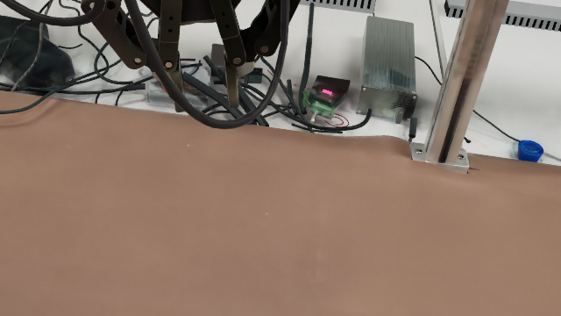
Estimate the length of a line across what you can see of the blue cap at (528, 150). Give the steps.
Physical size ~ 3.5 cm
Opposite edges: (518, 149), (543, 152)
Apparent size = sqrt((543 - 518)**2 + (152 - 149)**2) = 25 px
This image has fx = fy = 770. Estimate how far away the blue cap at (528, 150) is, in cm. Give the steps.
Distance = focal length * physical size / apparent size = 770 * 3.5 / 25 = 107.8 cm
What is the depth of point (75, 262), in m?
0.85
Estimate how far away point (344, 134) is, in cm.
113.3
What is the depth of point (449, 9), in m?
1.43
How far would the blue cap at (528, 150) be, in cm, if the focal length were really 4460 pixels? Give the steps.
Distance = focal length * physical size / apparent size = 4460 * 3.5 / 25 = 624.4 cm
